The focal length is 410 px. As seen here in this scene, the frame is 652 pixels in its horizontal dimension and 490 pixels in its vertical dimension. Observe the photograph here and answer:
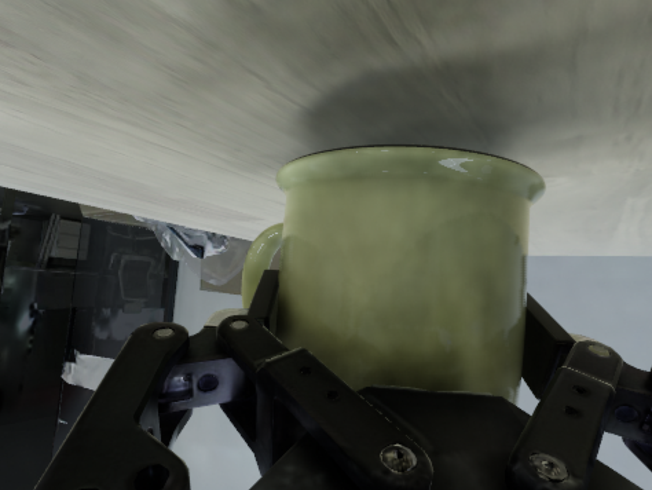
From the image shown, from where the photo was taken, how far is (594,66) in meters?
0.106

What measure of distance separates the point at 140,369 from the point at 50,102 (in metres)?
0.113

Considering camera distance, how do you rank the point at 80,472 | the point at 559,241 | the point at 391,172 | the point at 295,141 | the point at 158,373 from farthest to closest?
the point at 559,241
the point at 295,141
the point at 391,172
the point at 158,373
the point at 80,472

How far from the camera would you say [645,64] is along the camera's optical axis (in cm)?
10.4

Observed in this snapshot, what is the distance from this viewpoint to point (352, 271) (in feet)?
0.377

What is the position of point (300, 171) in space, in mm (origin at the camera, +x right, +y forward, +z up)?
(-8, 131, 23)

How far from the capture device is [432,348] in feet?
0.357

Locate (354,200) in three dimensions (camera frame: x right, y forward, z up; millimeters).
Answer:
(8, 118, 13)

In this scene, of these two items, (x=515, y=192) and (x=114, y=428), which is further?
(x=515, y=192)

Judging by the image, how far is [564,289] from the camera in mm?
1307

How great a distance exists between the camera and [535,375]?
0.427 feet

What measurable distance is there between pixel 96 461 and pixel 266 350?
4.2 centimetres

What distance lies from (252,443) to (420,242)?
0.221 ft

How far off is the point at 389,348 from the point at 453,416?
25mm

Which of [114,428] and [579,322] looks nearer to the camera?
[114,428]

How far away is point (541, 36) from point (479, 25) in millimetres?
15

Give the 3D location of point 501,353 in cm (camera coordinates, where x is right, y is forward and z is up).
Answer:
(4.9, 11.6, -3.0)

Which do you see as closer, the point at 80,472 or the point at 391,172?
the point at 80,472

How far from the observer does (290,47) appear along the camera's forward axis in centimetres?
10.6

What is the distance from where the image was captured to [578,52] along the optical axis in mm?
101

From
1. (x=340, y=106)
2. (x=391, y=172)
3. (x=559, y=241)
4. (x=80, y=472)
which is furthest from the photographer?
(x=559, y=241)

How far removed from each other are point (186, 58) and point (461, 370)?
11.3 centimetres

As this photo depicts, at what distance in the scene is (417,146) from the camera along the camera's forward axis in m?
0.110
